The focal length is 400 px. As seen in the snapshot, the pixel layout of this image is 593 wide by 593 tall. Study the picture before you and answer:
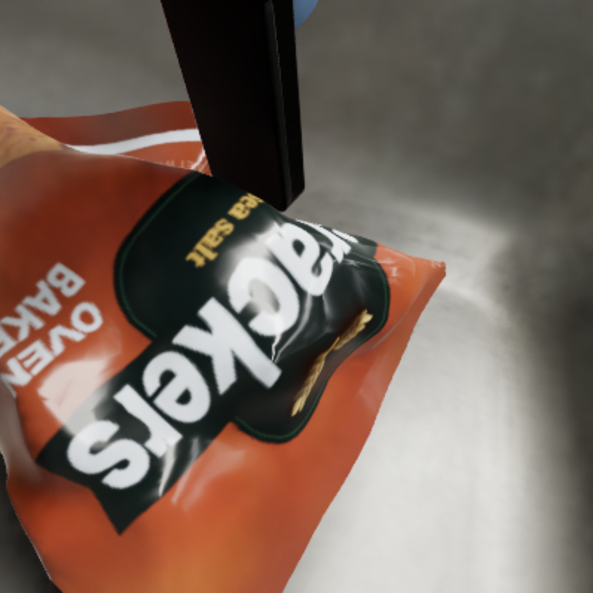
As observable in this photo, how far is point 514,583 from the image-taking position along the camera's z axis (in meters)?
0.096

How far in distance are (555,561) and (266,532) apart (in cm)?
8.0

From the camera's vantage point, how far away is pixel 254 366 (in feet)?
0.224

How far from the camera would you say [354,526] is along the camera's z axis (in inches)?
3.85

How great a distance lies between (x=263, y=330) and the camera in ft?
0.234

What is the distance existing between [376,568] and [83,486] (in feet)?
0.243

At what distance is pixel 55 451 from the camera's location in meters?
0.057

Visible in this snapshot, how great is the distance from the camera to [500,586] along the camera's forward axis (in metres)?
0.094

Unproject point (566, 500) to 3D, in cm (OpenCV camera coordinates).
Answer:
(7.5, 6.0, 11.6)

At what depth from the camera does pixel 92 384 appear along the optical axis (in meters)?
0.064

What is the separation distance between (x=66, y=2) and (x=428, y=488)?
280mm

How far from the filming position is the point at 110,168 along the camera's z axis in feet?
0.247

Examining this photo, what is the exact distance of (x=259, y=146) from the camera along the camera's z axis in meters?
0.084

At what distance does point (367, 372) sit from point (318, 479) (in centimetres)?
3.0

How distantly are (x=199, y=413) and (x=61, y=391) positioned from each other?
0.024 m

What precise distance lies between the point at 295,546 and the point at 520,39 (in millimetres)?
203

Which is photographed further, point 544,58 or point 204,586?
point 544,58

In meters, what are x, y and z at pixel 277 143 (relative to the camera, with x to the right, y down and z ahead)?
(-0.005, -0.024, 0.081)

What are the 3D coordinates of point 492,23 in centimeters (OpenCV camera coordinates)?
(6.8, -9.3, 19.9)
